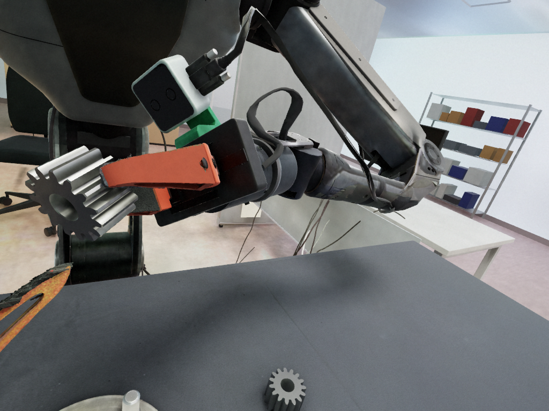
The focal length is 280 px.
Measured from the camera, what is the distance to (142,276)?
45.4 cm

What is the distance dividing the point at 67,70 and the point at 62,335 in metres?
0.371

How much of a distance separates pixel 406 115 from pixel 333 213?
3.366 feet

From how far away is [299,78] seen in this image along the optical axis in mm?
241

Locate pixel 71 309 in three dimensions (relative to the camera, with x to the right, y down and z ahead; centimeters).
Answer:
(-26.3, 13.5, 36.8)

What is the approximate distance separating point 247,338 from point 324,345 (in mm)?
112

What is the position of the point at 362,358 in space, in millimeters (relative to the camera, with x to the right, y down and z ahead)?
(124, 216, 401)

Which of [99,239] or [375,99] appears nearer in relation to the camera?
[375,99]

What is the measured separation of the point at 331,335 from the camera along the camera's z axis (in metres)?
0.429

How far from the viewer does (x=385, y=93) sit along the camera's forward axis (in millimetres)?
460

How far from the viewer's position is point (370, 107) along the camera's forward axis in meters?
0.459

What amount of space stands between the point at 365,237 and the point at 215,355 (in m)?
1.078

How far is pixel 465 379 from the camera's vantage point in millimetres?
407

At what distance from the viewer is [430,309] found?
551 millimetres

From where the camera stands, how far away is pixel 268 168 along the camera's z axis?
25.6 centimetres

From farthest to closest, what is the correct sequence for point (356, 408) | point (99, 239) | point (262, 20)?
point (99, 239), point (356, 408), point (262, 20)

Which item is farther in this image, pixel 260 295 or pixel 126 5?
pixel 260 295
